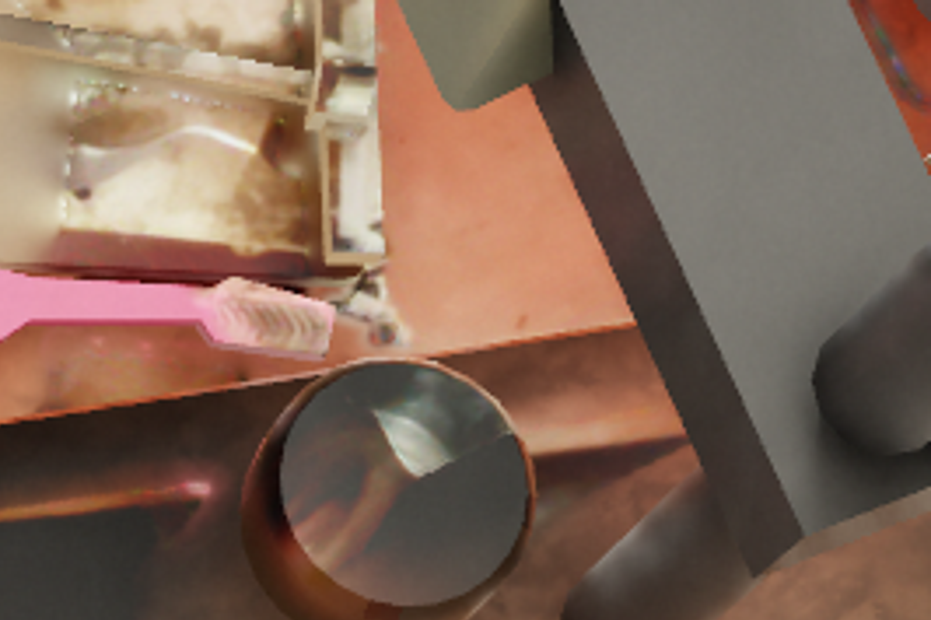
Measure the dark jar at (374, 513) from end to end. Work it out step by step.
True size ≈ 6.3 cm
Edges: (280, 609), (493, 395)
Size in the image = sqrt((493 - 280)^2 + (609 - 395)^2) = 302 px
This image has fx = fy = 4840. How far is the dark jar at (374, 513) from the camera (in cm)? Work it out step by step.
Distance = focal length * true size / size in the image = 4840 * 6.3 / 302 = 101.0 cm
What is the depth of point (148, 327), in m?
1.019
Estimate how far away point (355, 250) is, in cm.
101.2
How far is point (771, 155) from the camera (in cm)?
86.8
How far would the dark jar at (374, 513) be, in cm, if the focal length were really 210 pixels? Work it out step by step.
Distance = focal length * true size / size in the image = 210 * 6.3 / 302 = 4.4 cm
